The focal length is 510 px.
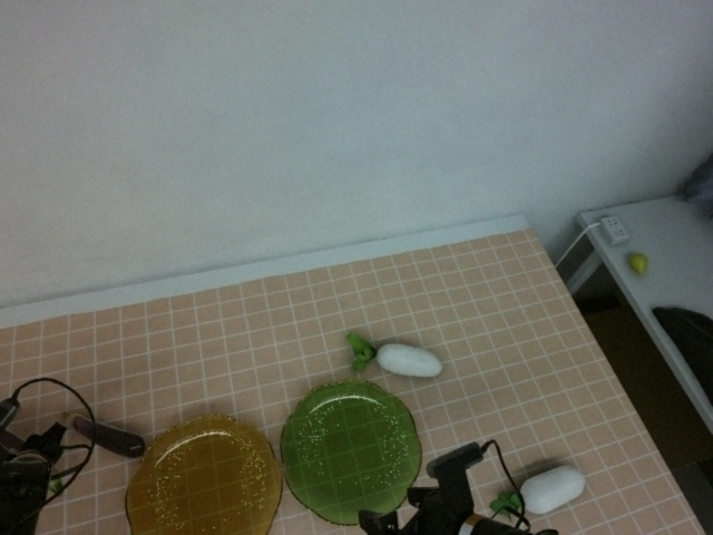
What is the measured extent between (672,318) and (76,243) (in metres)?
1.251

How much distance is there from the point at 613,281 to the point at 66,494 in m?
1.787

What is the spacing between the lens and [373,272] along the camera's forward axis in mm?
1144

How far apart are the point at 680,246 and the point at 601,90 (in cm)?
56.5

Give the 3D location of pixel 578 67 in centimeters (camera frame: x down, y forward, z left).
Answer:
(-35.6, 90.7, -39.5)

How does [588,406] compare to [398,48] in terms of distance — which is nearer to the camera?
[398,48]

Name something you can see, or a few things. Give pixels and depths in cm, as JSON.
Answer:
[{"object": "white radish", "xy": [537, 499], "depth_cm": 86.6}, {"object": "green plate", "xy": [326, 464], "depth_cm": 91.0}, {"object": "power strip", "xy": [613, 235], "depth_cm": 127.2}]

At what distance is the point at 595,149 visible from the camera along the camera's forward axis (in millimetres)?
1136

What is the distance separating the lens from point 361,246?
1179 millimetres

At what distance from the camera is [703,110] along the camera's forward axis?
1126mm

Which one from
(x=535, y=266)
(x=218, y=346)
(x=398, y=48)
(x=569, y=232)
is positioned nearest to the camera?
(x=398, y=48)

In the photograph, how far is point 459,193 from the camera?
1131mm

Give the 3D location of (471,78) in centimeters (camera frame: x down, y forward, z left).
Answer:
(-31.8, 86.0, -19.4)

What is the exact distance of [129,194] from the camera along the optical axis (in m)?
0.865

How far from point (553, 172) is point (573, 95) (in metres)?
0.230

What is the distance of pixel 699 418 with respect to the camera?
1.398m

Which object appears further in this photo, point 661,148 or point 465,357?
point 661,148

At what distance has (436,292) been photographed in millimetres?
1130
